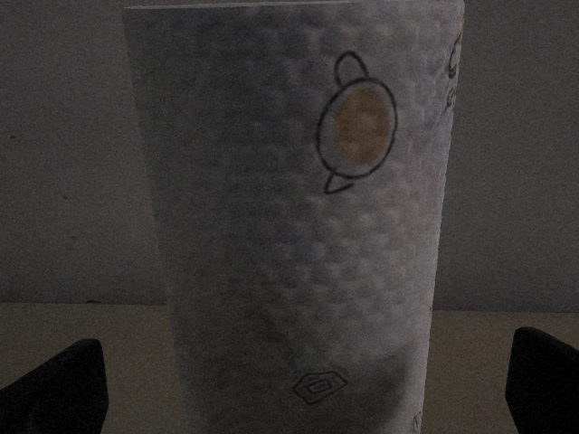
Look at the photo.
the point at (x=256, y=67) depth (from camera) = 89 mm
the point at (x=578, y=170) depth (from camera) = 355 mm
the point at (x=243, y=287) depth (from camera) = 110 mm
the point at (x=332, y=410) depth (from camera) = 124 mm
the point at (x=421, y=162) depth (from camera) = 107 mm
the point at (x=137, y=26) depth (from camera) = 100 mm
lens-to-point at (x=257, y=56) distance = 88 mm
